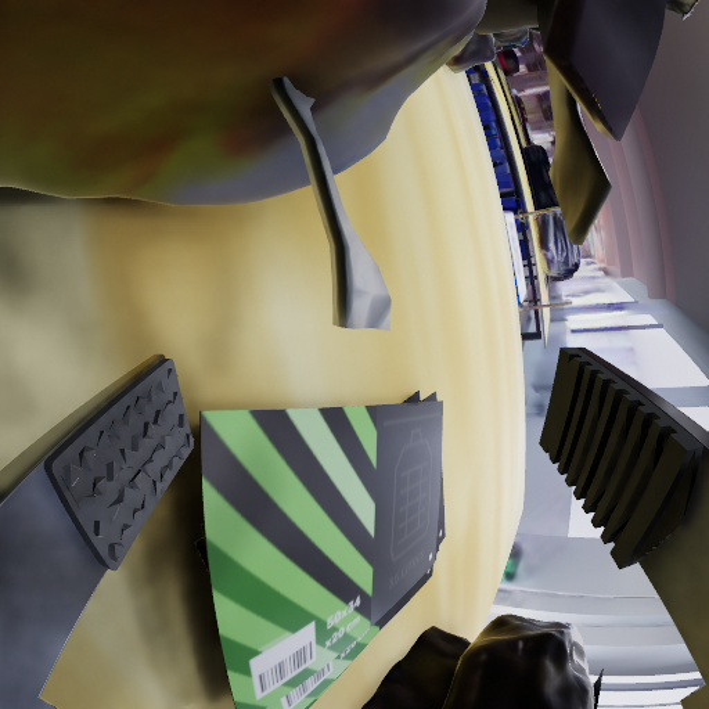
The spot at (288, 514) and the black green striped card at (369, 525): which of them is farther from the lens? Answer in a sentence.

Between the spot at (288, 514) and the black green striped card at (369, 525), the greater distance from the camera belongs to the black green striped card at (369, 525).

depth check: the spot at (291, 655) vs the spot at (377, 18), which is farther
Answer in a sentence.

As for the spot at (291, 655) and the spot at (377, 18), the farther away is the spot at (291, 655).

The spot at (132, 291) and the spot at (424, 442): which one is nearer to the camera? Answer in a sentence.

Measured from the camera, the closer of the spot at (132, 291) and the spot at (424, 442) is the spot at (132, 291).

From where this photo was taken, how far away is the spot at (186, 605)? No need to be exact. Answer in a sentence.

From the lens, the spot at (186, 605) is about 10 cm away.

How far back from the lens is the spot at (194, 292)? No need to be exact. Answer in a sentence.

The spot at (194, 292) appears at a camera distance of 12 cm.

